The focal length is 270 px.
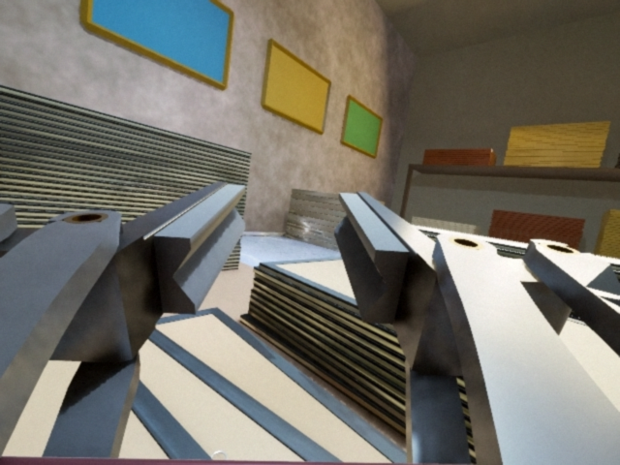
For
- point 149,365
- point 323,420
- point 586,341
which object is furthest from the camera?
point 586,341

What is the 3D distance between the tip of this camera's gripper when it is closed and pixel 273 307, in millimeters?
379

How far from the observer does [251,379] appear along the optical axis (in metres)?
0.311

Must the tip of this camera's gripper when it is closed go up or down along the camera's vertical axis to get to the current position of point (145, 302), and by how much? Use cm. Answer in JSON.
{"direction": "down", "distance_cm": 2.4}

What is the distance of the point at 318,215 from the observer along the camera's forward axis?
5.128ft

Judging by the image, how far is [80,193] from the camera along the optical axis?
55.4cm

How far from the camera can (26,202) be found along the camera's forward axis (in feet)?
1.642

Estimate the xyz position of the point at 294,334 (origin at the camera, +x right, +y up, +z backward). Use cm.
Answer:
(-2.5, -16.0, -43.0)

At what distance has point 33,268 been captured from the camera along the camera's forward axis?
3.0 centimetres

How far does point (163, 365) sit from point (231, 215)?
26.9 cm

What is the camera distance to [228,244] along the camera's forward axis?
0.094 metres

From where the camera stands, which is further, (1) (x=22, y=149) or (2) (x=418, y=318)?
(1) (x=22, y=149)

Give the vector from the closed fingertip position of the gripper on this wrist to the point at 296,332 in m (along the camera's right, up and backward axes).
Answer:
(-0.012, -0.166, -0.306)

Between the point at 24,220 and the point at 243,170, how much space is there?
47.6 cm

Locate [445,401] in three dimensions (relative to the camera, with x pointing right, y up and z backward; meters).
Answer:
(0.025, -0.031, -0.050)

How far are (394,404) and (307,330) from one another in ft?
0.481

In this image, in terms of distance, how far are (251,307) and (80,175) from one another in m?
0.433

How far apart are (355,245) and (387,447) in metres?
0.248

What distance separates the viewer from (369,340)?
337 mm

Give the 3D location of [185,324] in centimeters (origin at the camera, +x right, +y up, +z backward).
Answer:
(-18.7, -13.7, -41.1)

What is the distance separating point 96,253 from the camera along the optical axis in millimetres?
36

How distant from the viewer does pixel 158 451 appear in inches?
7.40

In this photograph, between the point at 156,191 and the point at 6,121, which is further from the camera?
the point at 156,191

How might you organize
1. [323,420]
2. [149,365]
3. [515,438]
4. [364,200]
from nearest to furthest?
[515,438], [364,200], [323,420], [149,365]

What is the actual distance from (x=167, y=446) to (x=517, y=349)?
0.248 metres

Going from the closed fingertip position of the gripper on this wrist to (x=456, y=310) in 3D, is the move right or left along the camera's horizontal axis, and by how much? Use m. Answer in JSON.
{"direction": "right", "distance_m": 0.026}

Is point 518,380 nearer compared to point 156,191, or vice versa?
point 518,380
